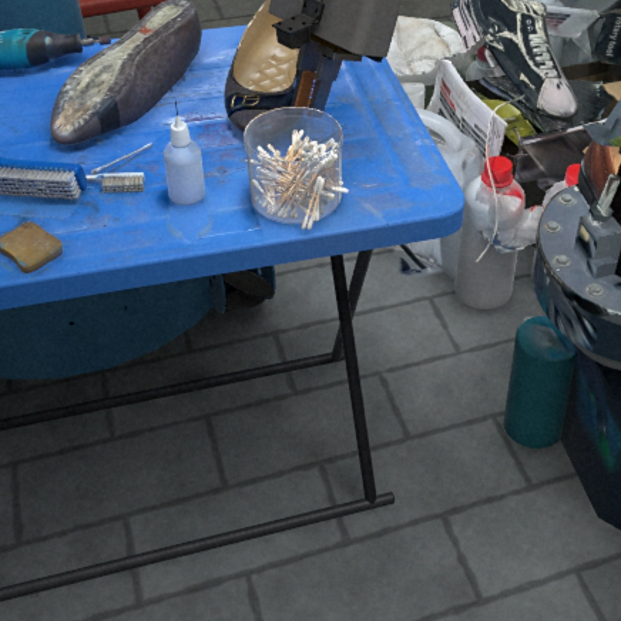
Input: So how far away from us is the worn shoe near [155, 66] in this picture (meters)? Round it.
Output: ~1.0m
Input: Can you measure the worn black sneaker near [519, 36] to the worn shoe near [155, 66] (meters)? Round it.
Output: ~0.7m
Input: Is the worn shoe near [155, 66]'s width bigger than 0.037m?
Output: yes
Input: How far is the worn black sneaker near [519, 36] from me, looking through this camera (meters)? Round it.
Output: ~1.5m
